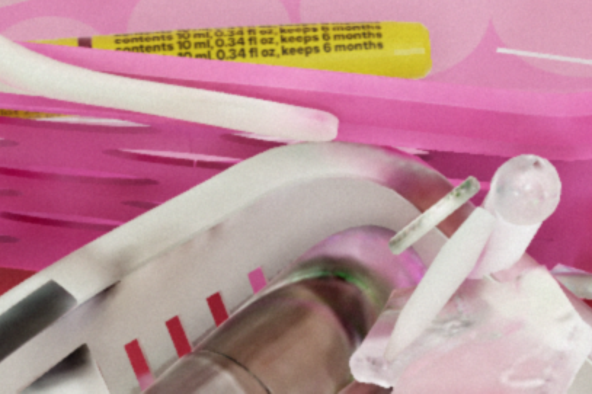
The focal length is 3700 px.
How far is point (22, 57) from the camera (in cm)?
70.0
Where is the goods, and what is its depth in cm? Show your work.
Location: (483, 327)
Endpoints: (436, 256), (574, 376)
Size in pixels = √((574 - 436)² + (376 - 256)²) = 183 px
Actual size ≈ 3.4 cm
Depth = focal length · actual size / size in pixels = 3700 · 3.4 / 183 = 68.7 cm
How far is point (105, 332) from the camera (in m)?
0.69
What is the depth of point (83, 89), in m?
0.70
